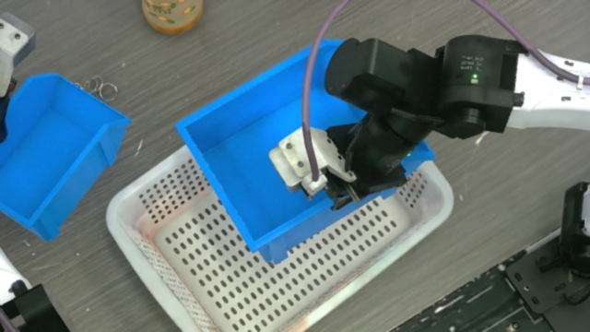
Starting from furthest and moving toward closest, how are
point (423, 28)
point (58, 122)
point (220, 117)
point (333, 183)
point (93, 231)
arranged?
point (423, 28)
point (93, 231)
point (58, 122)
point (220, 117)
point (333, 183)

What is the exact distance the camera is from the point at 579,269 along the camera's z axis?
136.0cm

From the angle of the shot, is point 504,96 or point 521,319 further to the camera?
point 521,319

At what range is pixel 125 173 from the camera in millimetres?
1451

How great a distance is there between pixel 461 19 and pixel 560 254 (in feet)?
1.169

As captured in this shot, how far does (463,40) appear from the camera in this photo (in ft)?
3.289

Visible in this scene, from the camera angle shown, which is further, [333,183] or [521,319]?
[521,319]

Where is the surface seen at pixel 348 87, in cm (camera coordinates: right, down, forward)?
(4.8, -7.1, 101.0)

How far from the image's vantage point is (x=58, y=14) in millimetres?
1535

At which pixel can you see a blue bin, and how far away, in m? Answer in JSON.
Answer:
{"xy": [41, 175], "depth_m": 1.301}

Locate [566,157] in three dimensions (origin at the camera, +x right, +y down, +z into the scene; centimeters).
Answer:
(35.1, -1.1, 145.2)

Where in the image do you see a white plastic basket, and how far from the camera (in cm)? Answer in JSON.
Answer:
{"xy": [329, 293], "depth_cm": 133.2}

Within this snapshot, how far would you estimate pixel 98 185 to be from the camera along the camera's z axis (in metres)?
1.445

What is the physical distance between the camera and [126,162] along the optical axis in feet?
4.777

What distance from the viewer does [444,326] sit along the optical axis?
54.02 inches

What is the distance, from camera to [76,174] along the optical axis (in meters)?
1.241

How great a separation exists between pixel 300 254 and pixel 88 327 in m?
0.276

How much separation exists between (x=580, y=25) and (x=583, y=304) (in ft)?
1.287

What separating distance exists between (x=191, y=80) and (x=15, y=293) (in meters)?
0.617
